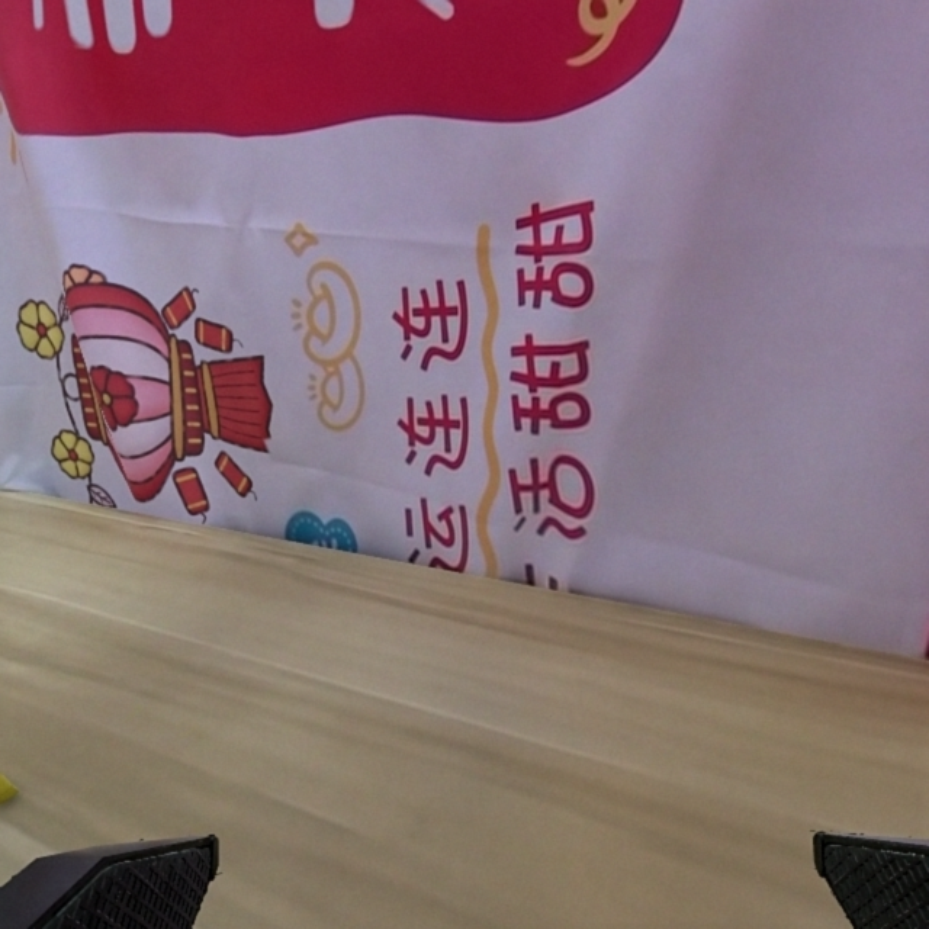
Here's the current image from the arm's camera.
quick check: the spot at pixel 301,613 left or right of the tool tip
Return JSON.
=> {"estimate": "left"}
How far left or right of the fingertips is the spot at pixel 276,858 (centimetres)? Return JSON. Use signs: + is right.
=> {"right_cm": -8.3}
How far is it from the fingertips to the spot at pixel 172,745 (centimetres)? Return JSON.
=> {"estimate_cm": 29.4}
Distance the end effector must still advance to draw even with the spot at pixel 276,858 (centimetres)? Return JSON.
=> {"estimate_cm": 17.6}
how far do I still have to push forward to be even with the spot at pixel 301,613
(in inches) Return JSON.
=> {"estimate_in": 14.1}
